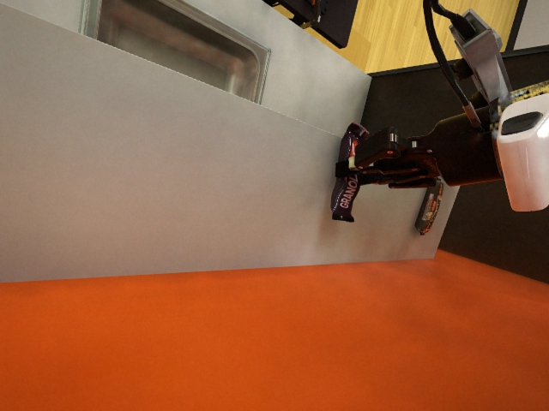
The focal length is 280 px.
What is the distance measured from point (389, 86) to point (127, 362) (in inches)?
49.33

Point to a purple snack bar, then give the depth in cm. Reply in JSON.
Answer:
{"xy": [352, 187], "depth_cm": 38.5}

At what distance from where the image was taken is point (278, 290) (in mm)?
325

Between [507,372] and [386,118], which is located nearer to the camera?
[507,372]

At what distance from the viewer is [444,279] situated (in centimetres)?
54.5

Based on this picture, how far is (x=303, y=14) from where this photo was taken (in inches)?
36.44

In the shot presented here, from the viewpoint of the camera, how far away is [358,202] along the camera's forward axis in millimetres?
479

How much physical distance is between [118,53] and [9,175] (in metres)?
0.12

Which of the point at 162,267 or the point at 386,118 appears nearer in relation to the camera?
the point at 162,267

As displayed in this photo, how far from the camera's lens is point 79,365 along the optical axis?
162mm

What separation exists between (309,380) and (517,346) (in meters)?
0.28

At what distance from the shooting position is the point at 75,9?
0.58 meters

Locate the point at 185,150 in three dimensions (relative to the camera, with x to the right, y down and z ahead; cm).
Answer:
(-8.9, -5.5, 28.1)

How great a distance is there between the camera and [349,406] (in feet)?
0.57

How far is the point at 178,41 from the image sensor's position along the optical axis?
815 mm

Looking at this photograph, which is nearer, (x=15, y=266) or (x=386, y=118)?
(x=15, y=266)

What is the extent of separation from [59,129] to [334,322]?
292 mm

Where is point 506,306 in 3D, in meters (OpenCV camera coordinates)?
(0.374, 0.164, 0.453)
